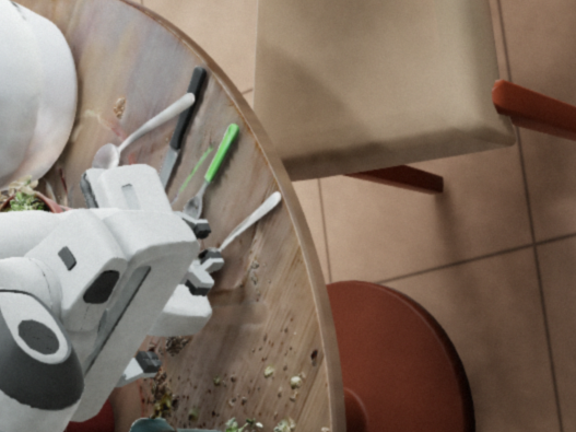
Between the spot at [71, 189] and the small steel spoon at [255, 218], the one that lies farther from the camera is the spot at [71, 189].
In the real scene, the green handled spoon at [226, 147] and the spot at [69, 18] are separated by 0.4 m, point to point.
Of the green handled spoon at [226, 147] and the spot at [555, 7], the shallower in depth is the green handled spoon at [226, 147].
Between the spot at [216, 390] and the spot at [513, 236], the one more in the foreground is the spot at [216, 390].
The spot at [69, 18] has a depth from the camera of 1.8 m.
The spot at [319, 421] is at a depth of 1.4 m.
